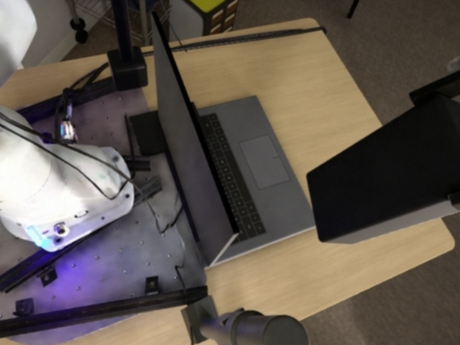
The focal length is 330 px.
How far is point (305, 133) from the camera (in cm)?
76.4
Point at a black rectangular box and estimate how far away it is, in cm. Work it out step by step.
Location: (396, 181)
Opposite edges: (370, 133), (425, 222)
Span in pixels = √((425 − 370)² + (222 − 133)²) = 105 px
Real span ≈ 8.2 cm
Depth = focal length × real span / span in pixels = 330 × 8.2 / 105 = 25.8 cm
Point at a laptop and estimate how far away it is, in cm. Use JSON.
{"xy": [250, 165], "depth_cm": 68.7}
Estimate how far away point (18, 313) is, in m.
0.509
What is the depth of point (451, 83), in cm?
22.5
